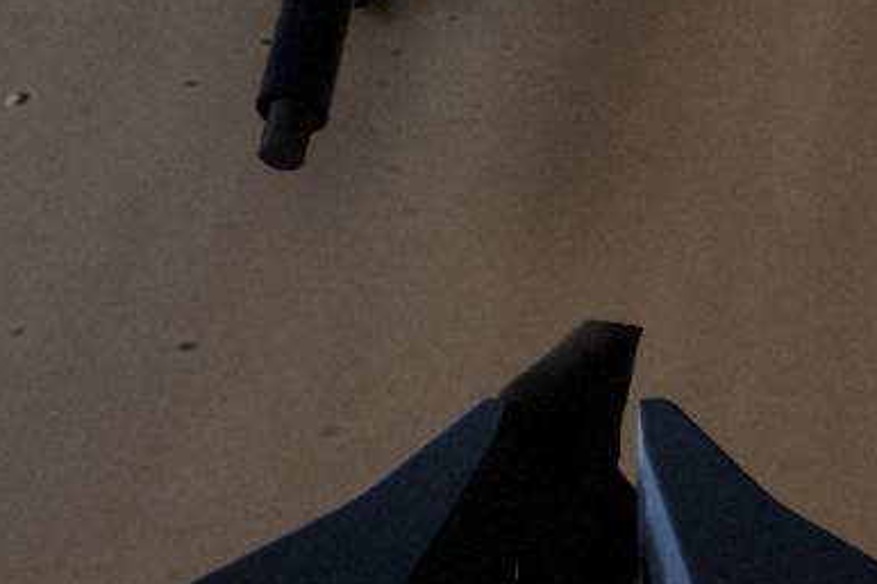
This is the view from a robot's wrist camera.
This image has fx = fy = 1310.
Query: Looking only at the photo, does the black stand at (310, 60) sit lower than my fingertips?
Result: no
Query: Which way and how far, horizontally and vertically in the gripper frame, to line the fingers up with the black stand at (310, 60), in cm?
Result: left: 5.9 cm and down: 1.6 cm
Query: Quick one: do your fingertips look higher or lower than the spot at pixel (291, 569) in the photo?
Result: higher
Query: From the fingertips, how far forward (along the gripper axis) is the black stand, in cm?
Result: 16.2 cm
